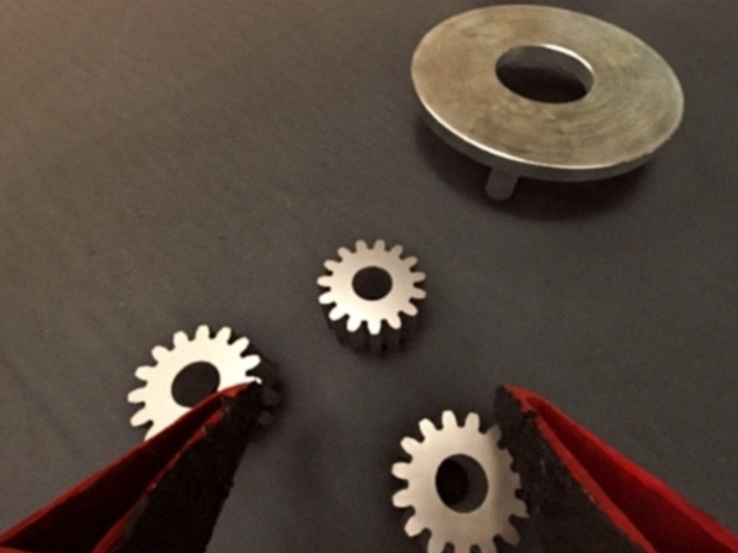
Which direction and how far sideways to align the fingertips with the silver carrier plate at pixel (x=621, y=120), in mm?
Best guess: 111 mm right.

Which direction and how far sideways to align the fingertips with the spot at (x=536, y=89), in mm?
Best guess: 99 mm right.

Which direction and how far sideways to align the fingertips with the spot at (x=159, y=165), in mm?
Best guess: 126 mm left.

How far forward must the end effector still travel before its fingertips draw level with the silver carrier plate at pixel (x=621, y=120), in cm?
9.2 cm.

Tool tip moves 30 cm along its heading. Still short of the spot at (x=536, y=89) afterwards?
No.

